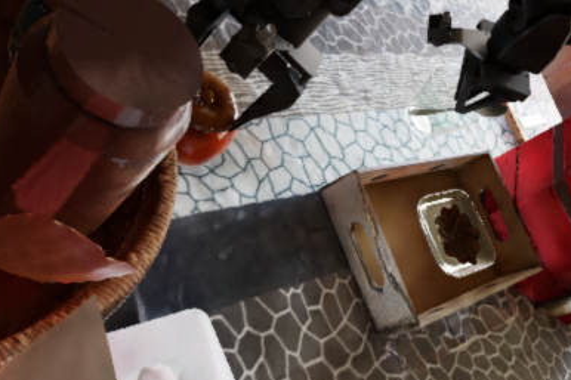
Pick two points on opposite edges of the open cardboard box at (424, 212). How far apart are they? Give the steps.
True size ≈ 17.4 cm
Edge pixels: (404, 161), (461, 308)
Apparent size = √((461 - 404)² + (308 - 161)²) = 158 px
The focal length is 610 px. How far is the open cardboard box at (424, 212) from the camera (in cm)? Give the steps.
Depth = focal length × true size / apparent size = 610 × 17.4 / 158 = 67.2 cm
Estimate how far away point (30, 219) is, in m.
0.291
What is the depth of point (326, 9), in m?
0.480
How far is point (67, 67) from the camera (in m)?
0.325
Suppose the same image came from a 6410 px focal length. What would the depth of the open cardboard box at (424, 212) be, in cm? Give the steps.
Depth = focal length × true size / apparent size = 6410 × 17.4 / 158 = 705.9 cm
